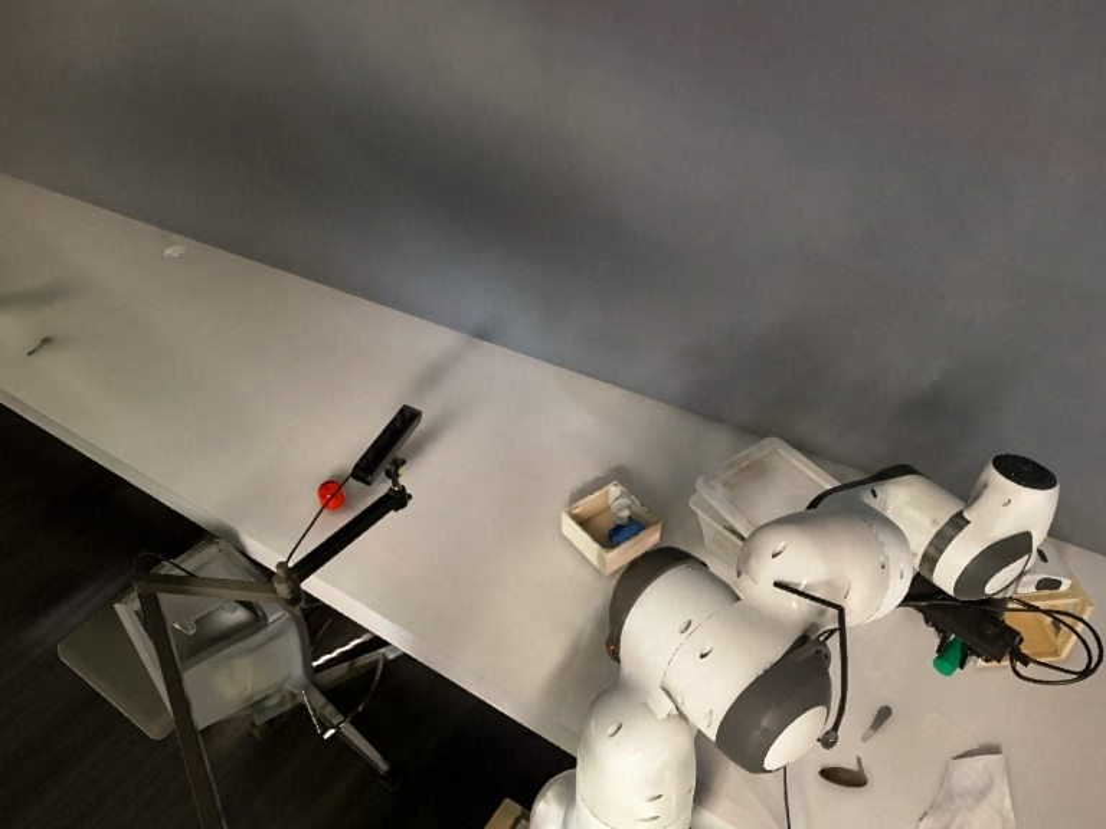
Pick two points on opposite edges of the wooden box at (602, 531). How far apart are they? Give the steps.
Actual size ≈ 14.9 cm
Edges: (577, 547), (644, 505)
Size in pixels = √((644 - 577)² + (547 - 505)²) = 79 px
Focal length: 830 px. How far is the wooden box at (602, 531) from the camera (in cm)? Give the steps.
Distance = focal length × actual size / size in pixels = 830 × 14.9 / 79 = 156.5 cm
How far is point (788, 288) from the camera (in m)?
1.50
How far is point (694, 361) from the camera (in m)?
1.74
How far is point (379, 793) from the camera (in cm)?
233.0
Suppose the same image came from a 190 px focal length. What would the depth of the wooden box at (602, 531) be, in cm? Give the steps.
Distance = focal length × actual size / size in pixels = 190 × 14.9 / 79 = 35.8 cm
